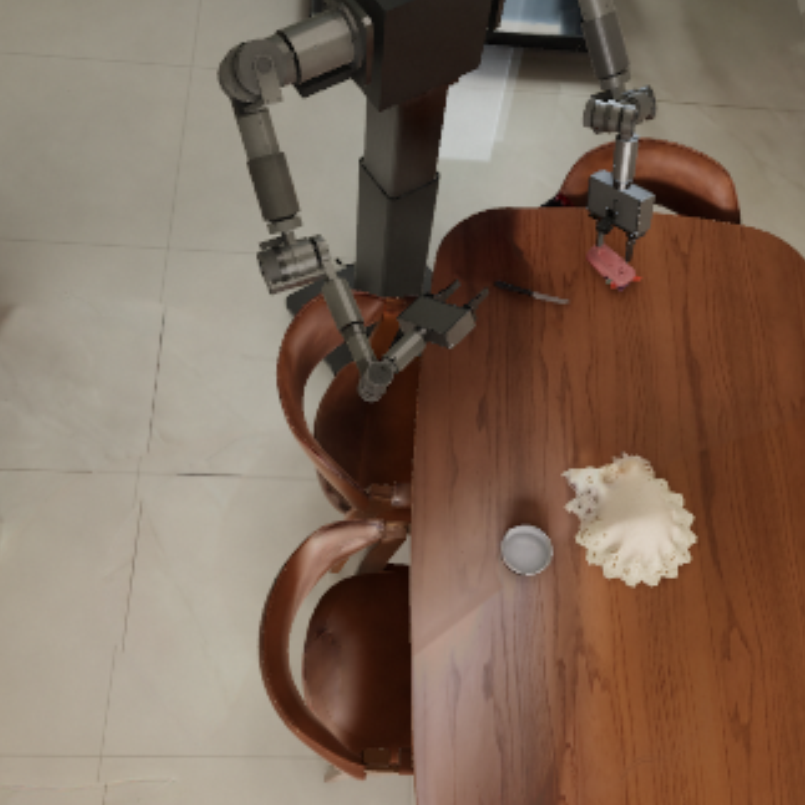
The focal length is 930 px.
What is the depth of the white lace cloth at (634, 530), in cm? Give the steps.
Physical size ~ 28.9 cm
Endpoints: (611, 459), (653, 585)
Apparent size = sqrt((653 - 611)**2 + (585 - 459)**2) = 133 px
Distance from the camera = focal length * physical size / apparent size = 930 * 28.9 / 133 = 202.1 cm
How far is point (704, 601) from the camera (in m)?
1.996
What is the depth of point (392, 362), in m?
1.951
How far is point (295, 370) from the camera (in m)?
2.130
